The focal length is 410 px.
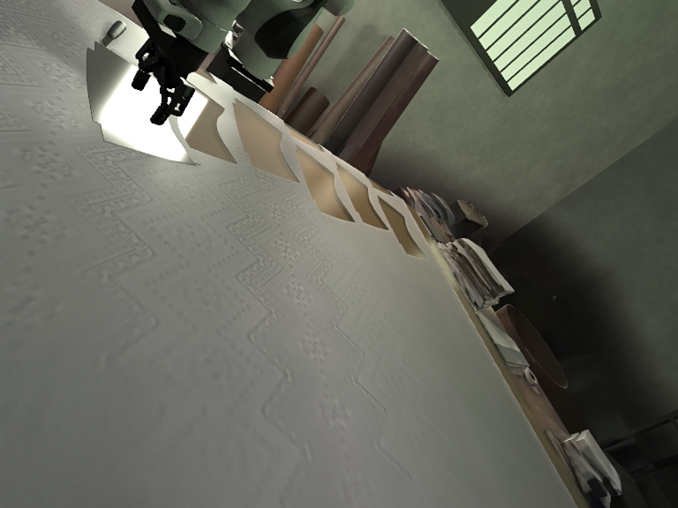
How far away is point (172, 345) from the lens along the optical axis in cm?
49.8

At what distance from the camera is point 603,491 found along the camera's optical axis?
1.159 meters

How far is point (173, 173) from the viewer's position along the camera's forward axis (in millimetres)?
709

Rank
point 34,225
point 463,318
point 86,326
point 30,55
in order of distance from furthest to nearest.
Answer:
point 463,318, point 30,55, point 34,225, point 86,326

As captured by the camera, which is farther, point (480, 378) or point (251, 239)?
point (480, 378)

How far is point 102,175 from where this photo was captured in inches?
23.14

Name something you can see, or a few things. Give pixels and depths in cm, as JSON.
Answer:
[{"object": "grey curved flat panel", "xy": [131, 115], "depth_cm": 71.4}, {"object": "material roll", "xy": [380, 78], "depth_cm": 214.5}]

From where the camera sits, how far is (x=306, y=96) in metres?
2.324

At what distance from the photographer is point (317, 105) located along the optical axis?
2.324 metres

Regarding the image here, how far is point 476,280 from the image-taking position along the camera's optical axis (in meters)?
1.575

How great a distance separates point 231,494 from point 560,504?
0.941 meters

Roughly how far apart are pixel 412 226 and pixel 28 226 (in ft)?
4.290

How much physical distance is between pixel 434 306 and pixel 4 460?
106.0 centimetres

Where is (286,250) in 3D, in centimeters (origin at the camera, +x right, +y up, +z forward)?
(-10.4, 0.6, 82.0)

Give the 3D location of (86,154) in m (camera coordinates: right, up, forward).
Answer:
(-0.358, 0.141, 0.590)

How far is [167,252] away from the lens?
0.585m

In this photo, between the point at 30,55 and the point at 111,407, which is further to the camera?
the point at 30,55

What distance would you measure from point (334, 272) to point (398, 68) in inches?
63.57
